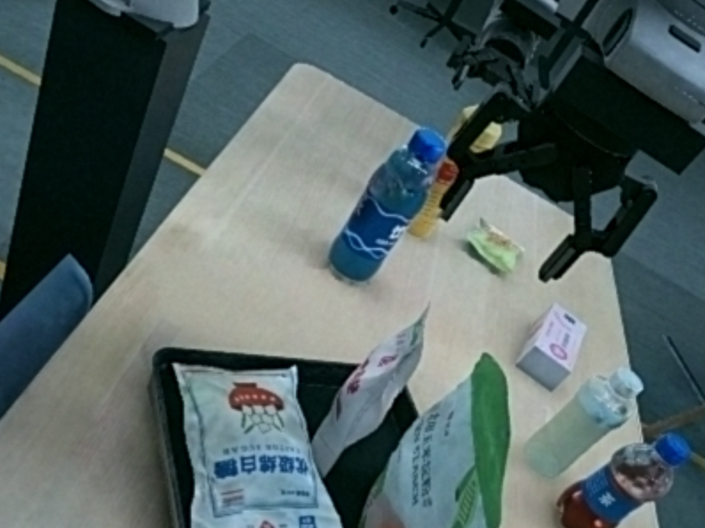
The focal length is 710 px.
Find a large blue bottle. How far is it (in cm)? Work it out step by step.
Pixel: (376, 232)
Opposite edges: (346, 278), (417, 156)
Apparent size = √((417 - 346)² + (278 - 156)²) = 141 px
Physical size ≈ 17.7 cm
Depth = focal length × physical size / apparent size = 710 × 17.7 / 141 = 89.1 cm
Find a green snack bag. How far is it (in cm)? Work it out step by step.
Pixel: (491, 240)
Opposite edges: (473, 230), (515, 261)
Apparent size = √((515 - 473)² + (261 - 230)²) = 52 px
Physical size ≈ 8.3 cm
Depth = focal length × physical size / apparent size = 710 × 8.3 / 52 = 113.3 cm
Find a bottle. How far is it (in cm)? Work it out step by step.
Pixel: (565, 429)
Opposite edges: (559, 411), (593, 445)
Apparent size = √((593 - 559)² + (445 - 411)²) = 48 px
Physical size ≈ 5.1 cm
Depth = focal length × physical size / apparent size = 710 × 5.1 / 48 = 75.4 cm
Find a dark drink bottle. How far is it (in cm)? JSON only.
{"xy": [606, 504], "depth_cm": 73.8}
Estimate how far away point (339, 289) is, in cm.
89.0
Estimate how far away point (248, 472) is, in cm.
58.7
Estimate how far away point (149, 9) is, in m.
0.834
